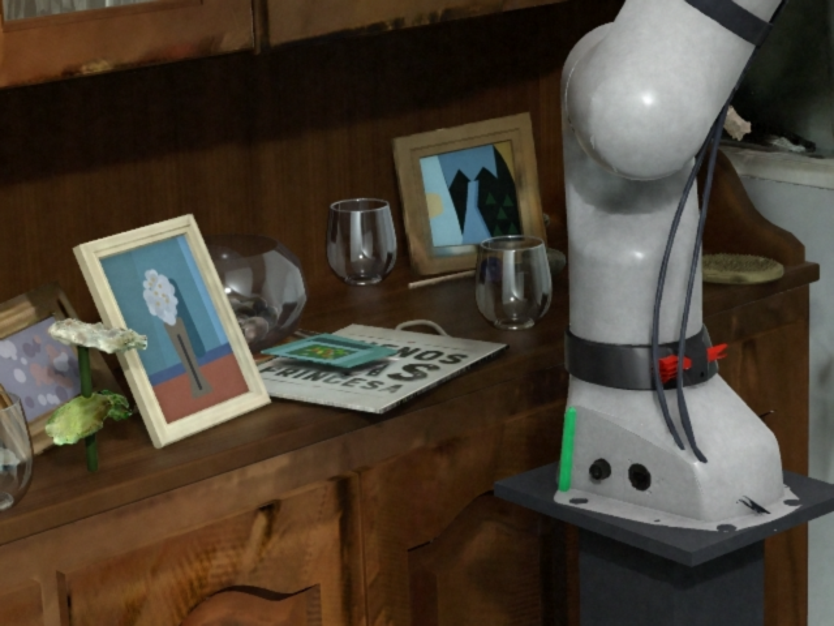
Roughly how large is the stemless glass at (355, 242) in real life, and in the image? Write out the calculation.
Actual size: about 8.3 cm
Edges: (325, 242), (397, 242)
Size in the image = 397 - 325 = 72 px
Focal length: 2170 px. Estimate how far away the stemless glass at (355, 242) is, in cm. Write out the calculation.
Depth = focal length * actual size / size in the image = 2170 * 8.3 / 72 = 250.2 cm
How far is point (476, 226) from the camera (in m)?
2.610
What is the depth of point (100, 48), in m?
1.955
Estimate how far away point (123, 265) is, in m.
2.032
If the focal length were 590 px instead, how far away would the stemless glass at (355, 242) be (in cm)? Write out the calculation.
Depth = focal length * actual size / size in the image = 590 * 8.3 / 72 = 68.0 cm
